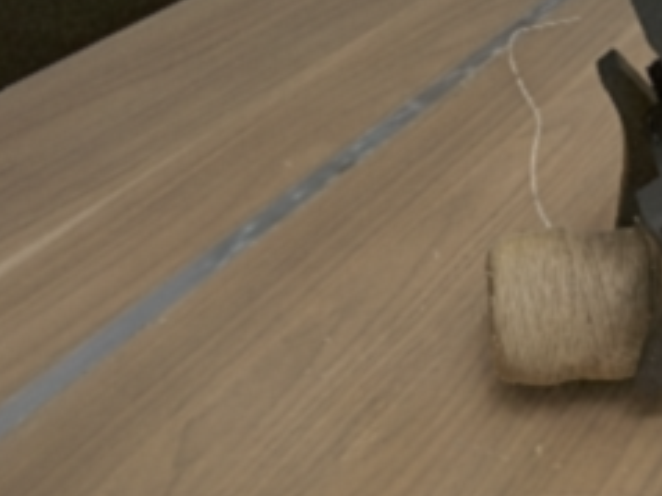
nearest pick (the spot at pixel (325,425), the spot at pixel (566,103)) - the spot at pixel (325,425)
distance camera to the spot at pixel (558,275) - 35.6 cm
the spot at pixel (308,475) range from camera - 40.4 cm
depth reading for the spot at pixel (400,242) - 50.8 cm
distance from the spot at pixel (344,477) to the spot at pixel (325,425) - 3.2 cm
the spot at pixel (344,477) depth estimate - 39.9 cm
